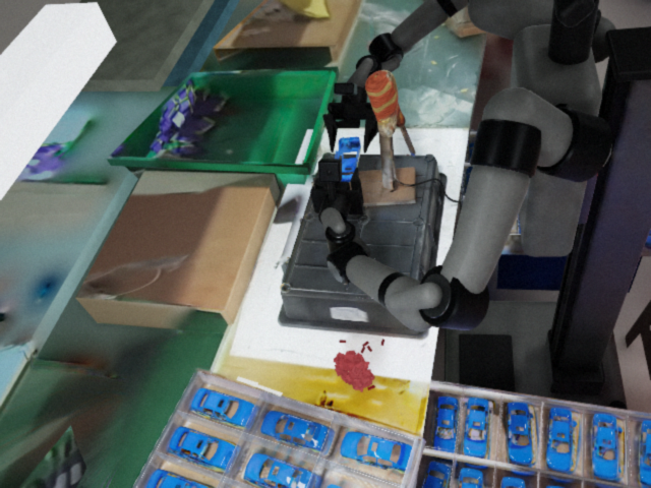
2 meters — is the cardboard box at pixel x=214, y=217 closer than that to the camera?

yes

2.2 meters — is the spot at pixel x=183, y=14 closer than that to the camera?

yes

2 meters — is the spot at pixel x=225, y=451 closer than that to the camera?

yes

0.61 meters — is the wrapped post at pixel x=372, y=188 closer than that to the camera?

no

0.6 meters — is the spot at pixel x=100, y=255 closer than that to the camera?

no

